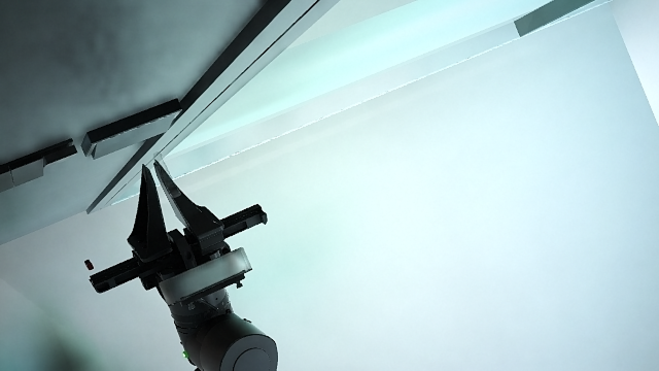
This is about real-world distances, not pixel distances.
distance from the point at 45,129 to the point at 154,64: 131 millimeters.
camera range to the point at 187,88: 812 millimeters.
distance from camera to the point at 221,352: 848 millimeters.
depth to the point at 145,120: 837 millimeters.
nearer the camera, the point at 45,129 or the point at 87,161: The point at 45,129.
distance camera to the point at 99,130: 824 millimeters.
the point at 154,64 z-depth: 625 millimeters.
